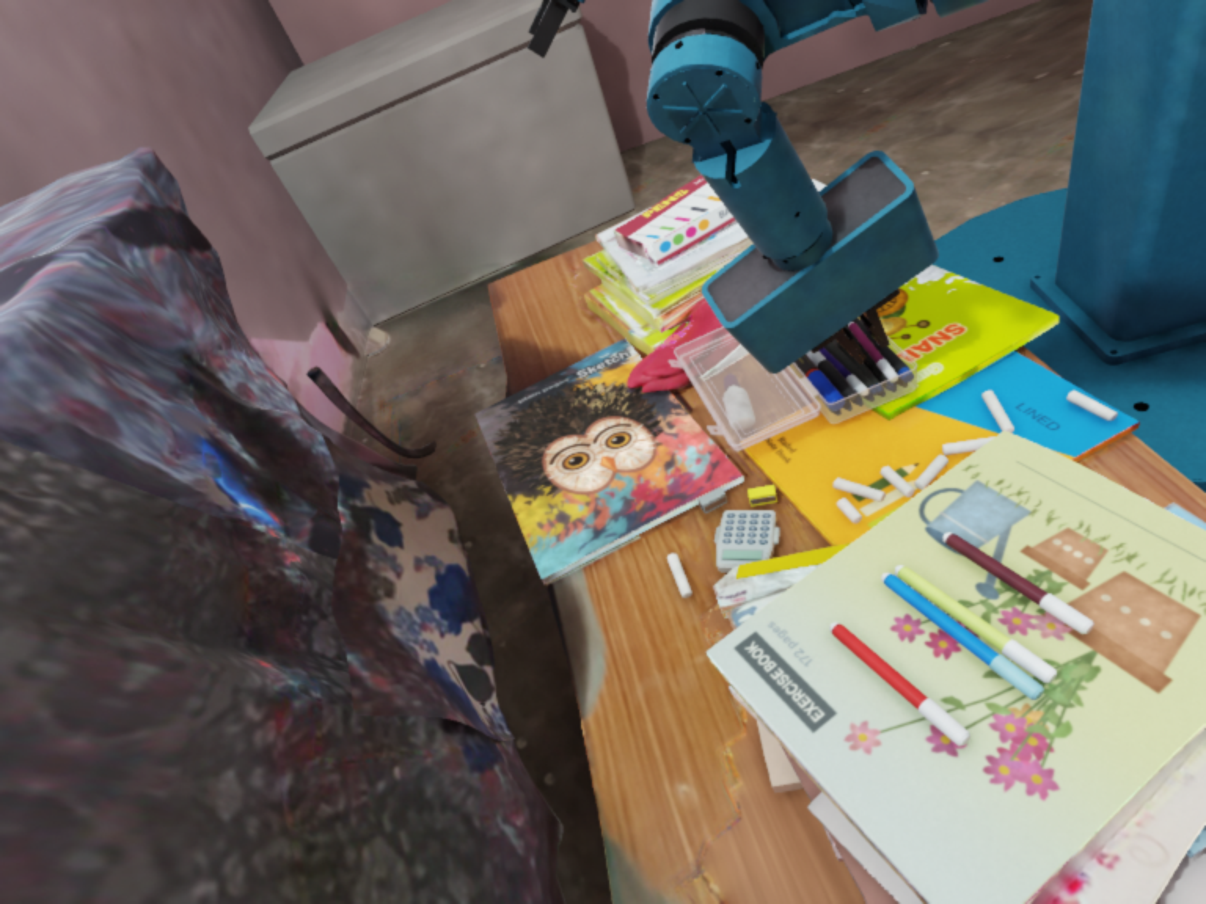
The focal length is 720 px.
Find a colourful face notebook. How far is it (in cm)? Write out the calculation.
Location: (599, 430)
Opposite edges: (509, 499), (684, 409)
Span in the image = √((684 − 509)² + (499 − 409)²) = 197 px
Physical span ≈ 18.9 cm
Depth = focal length × physical span ÷ span in the image = 720 × 18.9 ÷ 197 = 69.1 cm
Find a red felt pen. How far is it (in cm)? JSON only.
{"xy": [958, 735], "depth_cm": 34.3}
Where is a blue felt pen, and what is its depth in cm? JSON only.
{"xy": [1019, 680], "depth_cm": 35.2}
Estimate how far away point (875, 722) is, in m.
0.367
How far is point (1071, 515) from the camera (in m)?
0.413
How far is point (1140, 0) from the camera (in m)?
0.611
